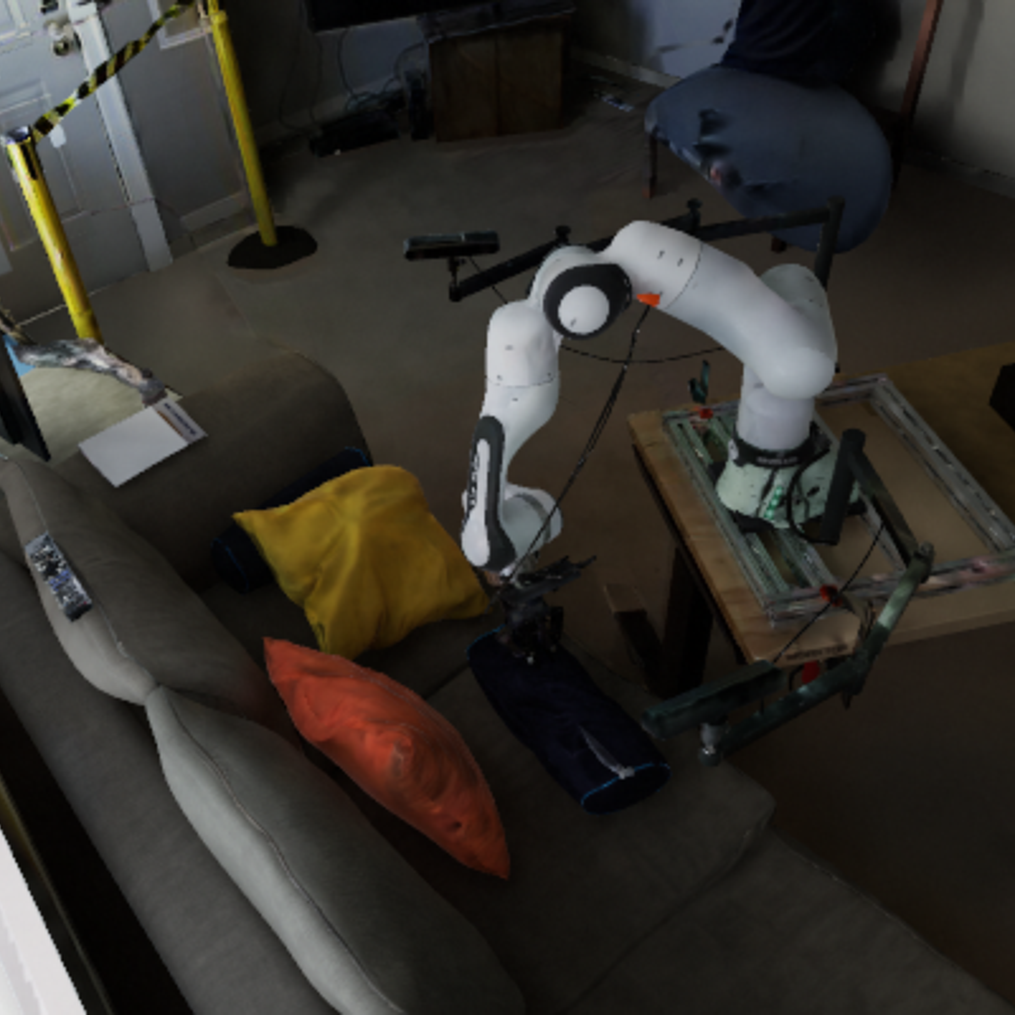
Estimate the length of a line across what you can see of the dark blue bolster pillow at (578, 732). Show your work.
Real size ≈ 39.2 cm
Edges: (484, 634), (642, 799)
Size in pixels = sqrt((642 - 484)^2 + (799 - 634)^2) = 228 px
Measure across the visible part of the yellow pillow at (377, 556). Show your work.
Real size ≈ 35.6 cm
Edges: (284, 591), (446, 531)
Size in pixels = sqrt((446 - 284)^2 + (591 - 531)^2) = 173 px
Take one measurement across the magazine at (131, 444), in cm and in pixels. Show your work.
Real size ≈ 22.6 cm
Edges: (95, 466), (186, 413)
Size in pixels = sqrt((186 - 95)^2 + (466 - 413)^2) = 105 px
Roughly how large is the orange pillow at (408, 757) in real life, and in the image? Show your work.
Real size ≈ 50.1 cm
Edges: (264, 641), (504, 834)
Size in pixels = sqrt((504 - 264)^2 + (834 - 641)^2) = 308 px
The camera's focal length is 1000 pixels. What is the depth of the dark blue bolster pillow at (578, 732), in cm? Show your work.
Depth = focal length * real size / size in pixels = 1000 * 39.2 / 228 = 171.9 cm
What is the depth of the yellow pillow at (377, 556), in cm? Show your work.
Depth = focal length * real size / size in pixels = 1000 * 35.6 / 173 = 205.8 cm
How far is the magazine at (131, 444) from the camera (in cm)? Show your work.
Depth = focal length * real size / size in pixels = 1000 * 22.6 / 105 = 215.2 cm
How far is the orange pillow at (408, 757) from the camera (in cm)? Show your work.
Depth = focal length * real size / size in pixels = 1000 * 50.1 / 308 = 162.7 cm
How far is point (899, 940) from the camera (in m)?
1.51
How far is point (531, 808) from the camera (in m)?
1.73
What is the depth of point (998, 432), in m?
1.80
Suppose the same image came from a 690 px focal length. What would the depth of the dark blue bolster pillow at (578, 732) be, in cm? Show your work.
Depth = focal length * real size / size in pixels = 690 * 39.2 / 228 = 118.6 cm
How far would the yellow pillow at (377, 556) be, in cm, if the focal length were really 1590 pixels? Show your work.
Depth = focal length * real size / size in pixels = 1590 * 35.6 / 173 = 327.2 cm
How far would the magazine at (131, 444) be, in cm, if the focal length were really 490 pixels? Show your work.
Depth = focal length * real size / size in pixels = 490 * 22.6 / 105 = 105.5 cm
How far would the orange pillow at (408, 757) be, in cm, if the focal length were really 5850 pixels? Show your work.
Depth = focal length * real size / size in pixels = 5850 * 50.1 / 308 = 951.6 cm
